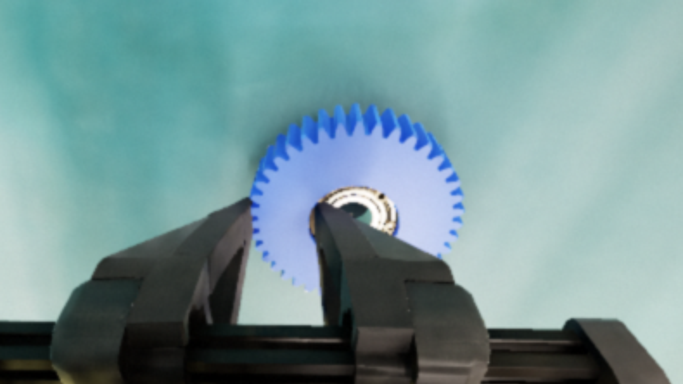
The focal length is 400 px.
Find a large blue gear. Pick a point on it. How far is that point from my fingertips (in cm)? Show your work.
Where the fingertips would meet: at (283, 213), depth ≈ 16.3 cm
Large blue gear: at (395, 170), depth ≈ 14.4 cm
Forward = object depth − fingertip depth = 14.4 − 16.3 = -1.9 cm
Right of the fingertips ≈ 4.0 cm
Down from the fingertips ≈ -1.5 cm
Straight-line distance = √(forward² + right² + down²) = √((-1.9)² + 4.0² + (-1.5)²) = 4.7 cm
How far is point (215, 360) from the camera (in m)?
0.081
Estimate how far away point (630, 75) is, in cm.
15.4
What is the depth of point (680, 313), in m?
0.223
